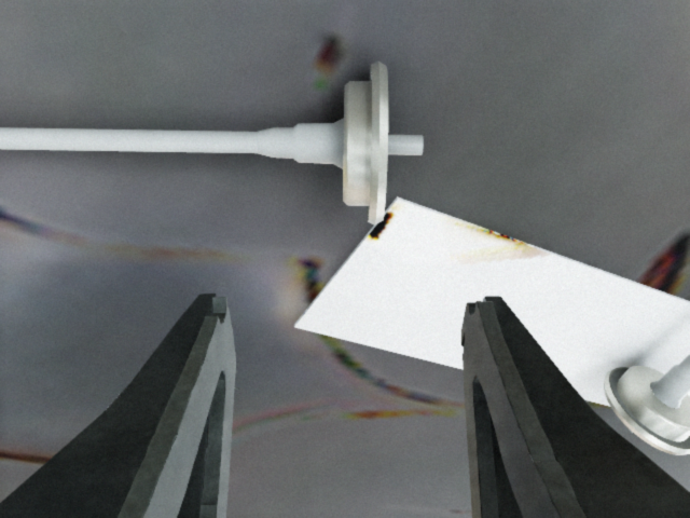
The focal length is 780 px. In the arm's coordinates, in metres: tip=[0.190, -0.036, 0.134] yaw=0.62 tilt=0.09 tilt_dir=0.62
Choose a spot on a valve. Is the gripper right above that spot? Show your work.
Valve: pixel (367, 106)
Where the gripper would land: (323, 123)
Offset right in the picture ≈ 0.006 m
Offset up in the picture ≈ 0.018 m
Picture right, in the arm's axes = (cos(yaw), sin(yaw)) = (cos(0.62), sin(0.62)) = (0.814, 0.581)
Picture up, in the arm's axes = (-sin(yaw), cos(yaw)) = (-0.581, 0.814)
Move = offset right · picture right + offset up · picture up = 0.006 · (0.814, 0.581) + 0.018 · (-0.581, 0.814) = (-0.006, 0.018) m
Target = tip + move = (0.190, -0.036) + (-0.006, 0.018) = (0.184, -0.018) m
Distance to move = √((-0.006)² + 0.018²) = 0.019 m
Lined up (within 0.02 m)? 0.019 < 0.02, so yes
